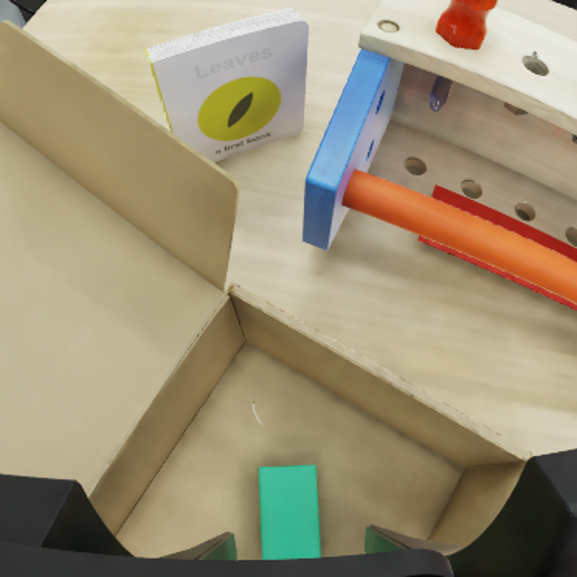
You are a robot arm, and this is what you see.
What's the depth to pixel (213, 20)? about 38.0 centimeters
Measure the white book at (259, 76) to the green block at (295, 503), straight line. about 23.0 centimeters
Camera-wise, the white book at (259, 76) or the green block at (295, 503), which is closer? the green block
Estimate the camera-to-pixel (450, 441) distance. about 20.7 centimeters
